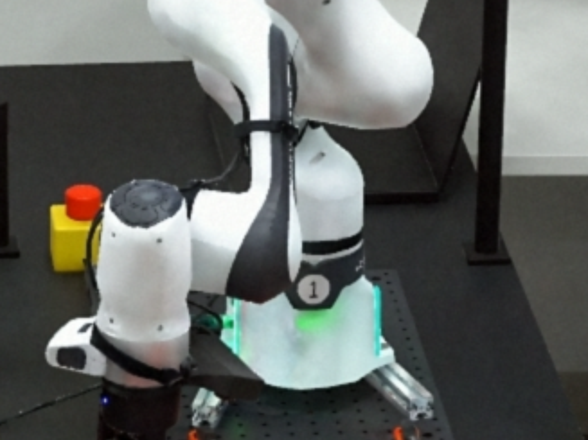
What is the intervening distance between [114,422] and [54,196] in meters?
1.088

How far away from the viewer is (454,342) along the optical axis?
16.749 feet

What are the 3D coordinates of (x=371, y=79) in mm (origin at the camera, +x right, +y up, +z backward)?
(78, 141, -4735)

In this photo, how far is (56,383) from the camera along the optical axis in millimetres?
4987

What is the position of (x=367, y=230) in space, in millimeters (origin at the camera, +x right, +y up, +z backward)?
(84, -12, -5388)

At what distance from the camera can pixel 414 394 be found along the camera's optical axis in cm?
490.6

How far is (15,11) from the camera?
6.371m

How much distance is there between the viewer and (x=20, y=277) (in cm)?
524.6

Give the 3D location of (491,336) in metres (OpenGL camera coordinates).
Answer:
(0.215, -0.127, -5.120)

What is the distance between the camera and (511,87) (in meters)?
5.892

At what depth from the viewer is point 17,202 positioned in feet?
17.875

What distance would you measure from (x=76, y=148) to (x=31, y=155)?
58mm

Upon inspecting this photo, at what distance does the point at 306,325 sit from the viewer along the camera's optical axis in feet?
15.969

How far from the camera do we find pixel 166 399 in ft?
14.419
